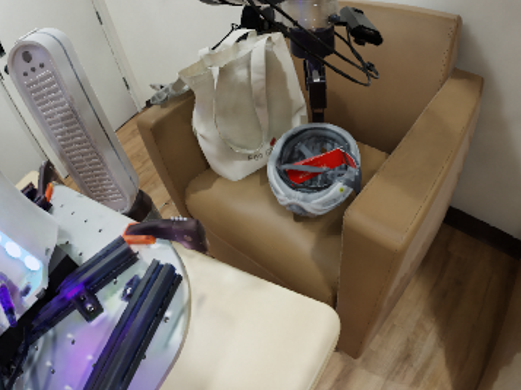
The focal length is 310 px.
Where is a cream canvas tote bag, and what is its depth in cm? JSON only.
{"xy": [232, 85], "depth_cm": 71.6}
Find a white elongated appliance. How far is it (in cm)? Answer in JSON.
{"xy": [40, 76], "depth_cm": 68.3}
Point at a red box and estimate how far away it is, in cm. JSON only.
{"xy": [333, 157], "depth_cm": 65.3}
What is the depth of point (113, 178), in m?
0.984
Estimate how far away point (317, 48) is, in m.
0.409
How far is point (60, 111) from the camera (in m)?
0.779
